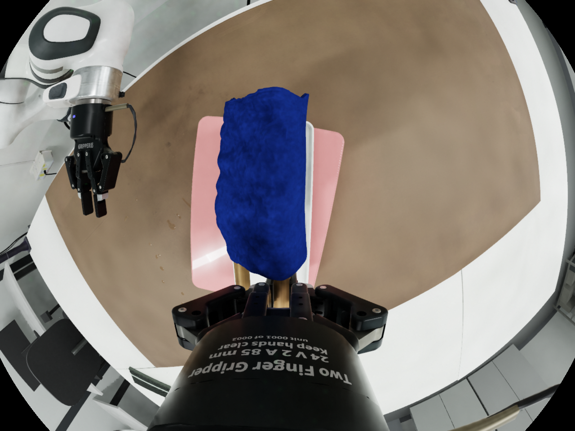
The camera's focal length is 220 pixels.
In the comparison between the dark ribbed slab at x=154, y=387 and the blue towel at x=262, y=240, the closer to the camera is the blue towel.
By my estimate, the point at x=312, y=382 is 42 mm from the camera.
The point at x=471, y=332 sits 546 mm from the camera.
The dark ribbed slab at x=154, y=387 and the blue towel at x=262, y=240 are 1120 mm apart.
Taking the point at x=180, y=312 as the reference, the point at x=134, y=280 is farther away by 399 mm.
The estimated depth of the point at x=218, y=264 from the camera is 366 mm.
